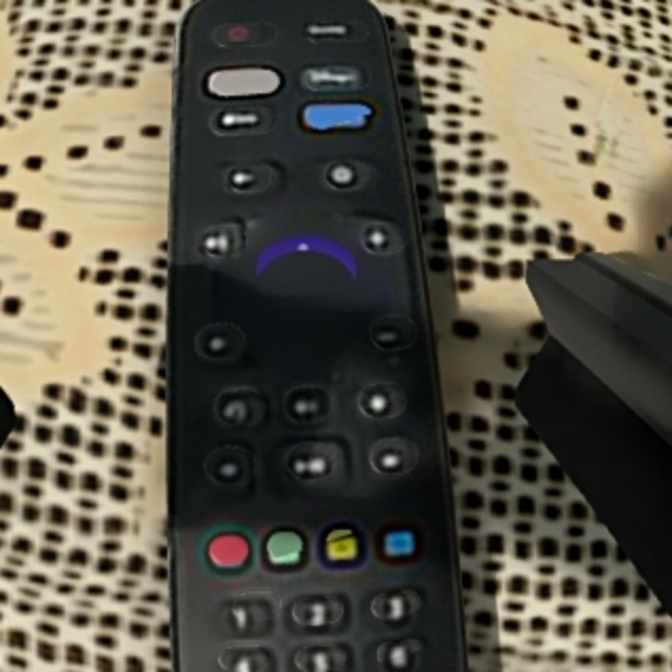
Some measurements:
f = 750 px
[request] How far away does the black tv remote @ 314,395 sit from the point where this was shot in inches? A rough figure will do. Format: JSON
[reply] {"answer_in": 5}
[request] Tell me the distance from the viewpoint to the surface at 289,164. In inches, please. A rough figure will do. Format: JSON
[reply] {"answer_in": 6}
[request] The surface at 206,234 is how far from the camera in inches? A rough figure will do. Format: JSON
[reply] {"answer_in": 5}
